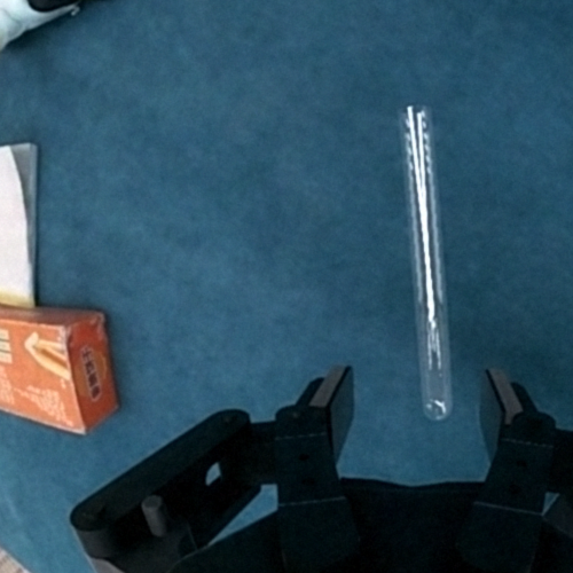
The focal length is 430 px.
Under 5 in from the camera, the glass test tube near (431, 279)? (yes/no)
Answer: no
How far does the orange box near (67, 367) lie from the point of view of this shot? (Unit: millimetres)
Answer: 295
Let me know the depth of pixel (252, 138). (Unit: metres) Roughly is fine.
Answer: 0.27
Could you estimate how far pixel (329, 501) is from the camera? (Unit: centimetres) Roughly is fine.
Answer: 6
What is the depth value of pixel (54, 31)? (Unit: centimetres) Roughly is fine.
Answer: 31
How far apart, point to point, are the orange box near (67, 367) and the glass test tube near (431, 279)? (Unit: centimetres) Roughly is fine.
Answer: 27
